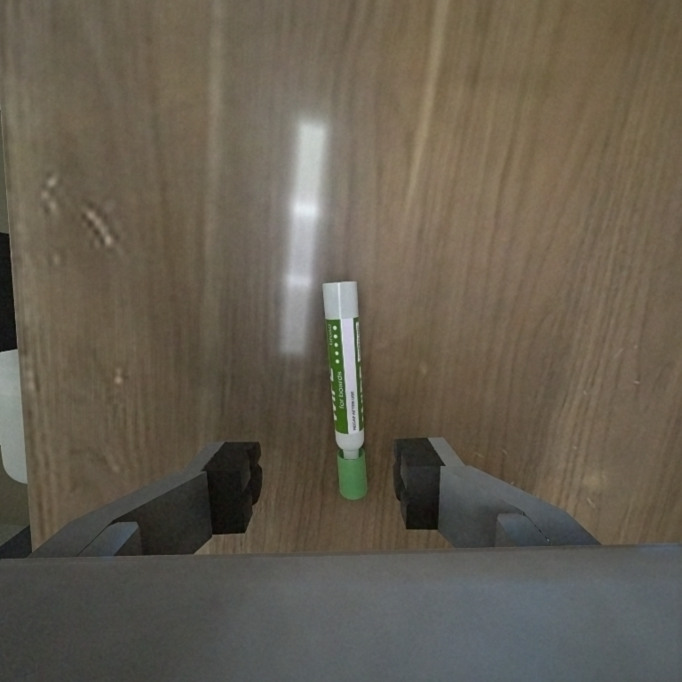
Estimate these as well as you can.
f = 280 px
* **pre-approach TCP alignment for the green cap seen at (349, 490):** 0.01m right, 0.06m down
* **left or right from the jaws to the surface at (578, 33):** right
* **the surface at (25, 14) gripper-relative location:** 0.15m left, 0.18m up, 0.07m forward
